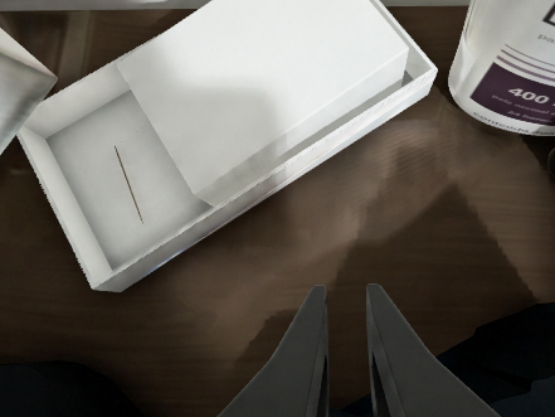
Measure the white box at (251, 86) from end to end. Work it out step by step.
Physical span: about 16.5 cm
Endpoints: (55, 213), (381, 3)
Span in pixels = sqrt((381 - 55)^2 + (213 - 3)^2) = 388 px
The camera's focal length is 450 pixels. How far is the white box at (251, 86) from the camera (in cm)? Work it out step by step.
Depth = focal length * physical span / span in pixels = 450 * 16.5 / 388 = 19.1 cm
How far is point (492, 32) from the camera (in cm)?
15.3
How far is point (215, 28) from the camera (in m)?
0.193
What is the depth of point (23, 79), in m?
0.065
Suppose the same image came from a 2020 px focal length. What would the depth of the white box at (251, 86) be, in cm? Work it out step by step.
Depth = focal length * physical span / span in pixels = 2020 * 16.5 / 388 = 85.9 cm
